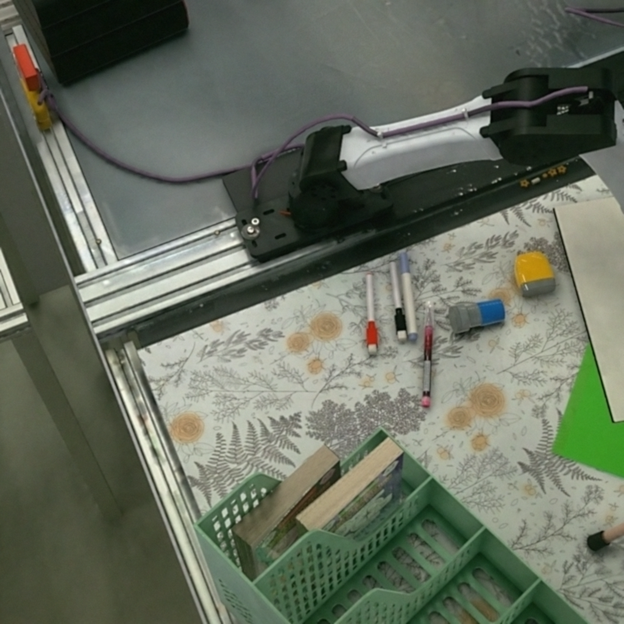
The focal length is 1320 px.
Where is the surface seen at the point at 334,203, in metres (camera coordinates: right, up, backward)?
(0.029, 0.137, -1.674)

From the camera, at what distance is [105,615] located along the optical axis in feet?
7.447

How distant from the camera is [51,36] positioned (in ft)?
5.722

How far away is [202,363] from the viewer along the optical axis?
1643 mm

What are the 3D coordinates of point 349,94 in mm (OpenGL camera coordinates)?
(52, 300, -1822)

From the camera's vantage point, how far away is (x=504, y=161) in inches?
69.54

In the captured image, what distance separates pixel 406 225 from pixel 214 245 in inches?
10.00

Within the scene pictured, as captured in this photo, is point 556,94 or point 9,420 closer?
point 556,94

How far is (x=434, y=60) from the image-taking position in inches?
72.64

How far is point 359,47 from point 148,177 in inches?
14.06

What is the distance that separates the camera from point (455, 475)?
156.5 centimetres

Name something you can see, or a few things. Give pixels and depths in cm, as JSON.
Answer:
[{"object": "green file organizer", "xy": [482, 545], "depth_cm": 149.3}, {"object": "pink music stand", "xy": [594, 542], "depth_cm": 150.2}, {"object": "bright green folder", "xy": [592, 423], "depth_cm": 158.7}, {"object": "purple cable", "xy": [51, 100], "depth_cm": 178.0}, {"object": "yellow rounded block", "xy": [531, 267], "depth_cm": 166.5}]

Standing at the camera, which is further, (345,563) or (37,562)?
(37,562)

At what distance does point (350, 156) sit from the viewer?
1.565m

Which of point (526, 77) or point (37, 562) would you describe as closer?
point (526, 77)

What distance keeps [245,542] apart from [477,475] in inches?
13.95

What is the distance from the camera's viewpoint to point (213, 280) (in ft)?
5.588

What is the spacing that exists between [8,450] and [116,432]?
0.198 meters
